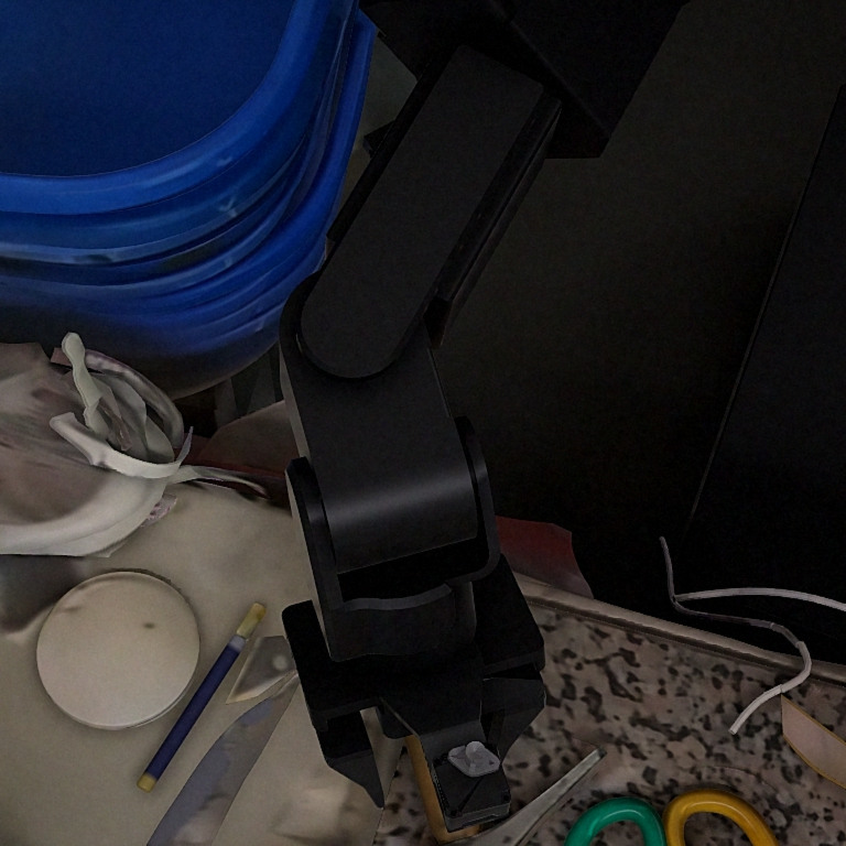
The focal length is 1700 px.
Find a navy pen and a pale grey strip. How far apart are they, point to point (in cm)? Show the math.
Navy pen: at (160, 756), depth ≈ 80.9 cm
Pale grey strip: at (196, 815), depth ≈ 80.4 cm
Offset across the image ≈ 3.3 cm
Depth offset = 80.9 - 80.4 = 0.5 cm
Total distance = sqrt(offset across the image^2 + depth offset^2) = sqrt(3.3^2 + 0.5^2) = 3.3 cm
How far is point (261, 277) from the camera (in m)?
1.000
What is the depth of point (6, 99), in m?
1.108
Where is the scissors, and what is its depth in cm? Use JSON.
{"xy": [648, 823], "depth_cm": 78.0}
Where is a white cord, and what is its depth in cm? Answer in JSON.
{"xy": [793, 682], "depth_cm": 81.1}
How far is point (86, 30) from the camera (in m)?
1.142
